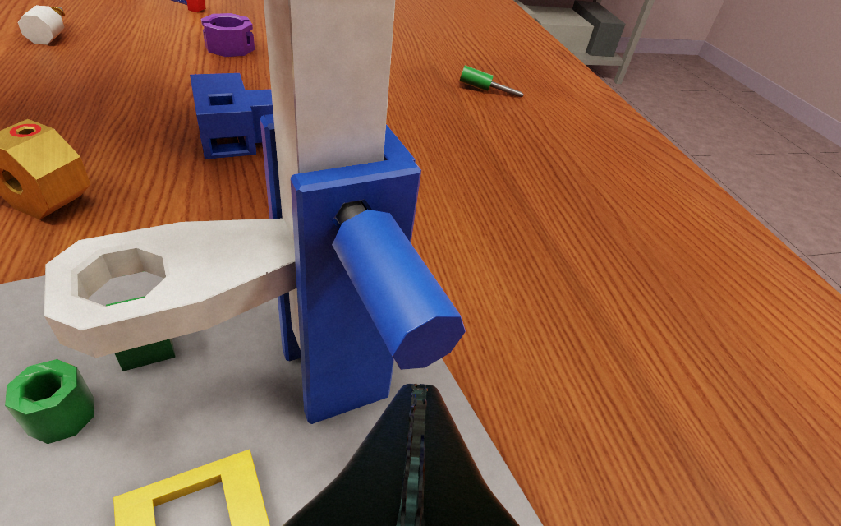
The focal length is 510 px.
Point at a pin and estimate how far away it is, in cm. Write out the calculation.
Location: (372, 256)
Opposite edges: (361, 299), (423, 262)
Span in pixels = sqrt((423 - 361)**2 + (299 - 262)**2) = 72 px
Actual span ~ 1.7 cm
Depth = focal length * actual span / span in pixels = 510 * 1.7 / 72 = 12.0 cm
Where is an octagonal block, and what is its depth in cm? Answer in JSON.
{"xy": [62, 174], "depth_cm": 27.3}
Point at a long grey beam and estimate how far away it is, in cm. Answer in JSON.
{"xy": [346, 48], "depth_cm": 11.6}
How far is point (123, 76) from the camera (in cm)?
41.9
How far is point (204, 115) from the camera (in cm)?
32.6
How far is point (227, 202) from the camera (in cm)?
31.6
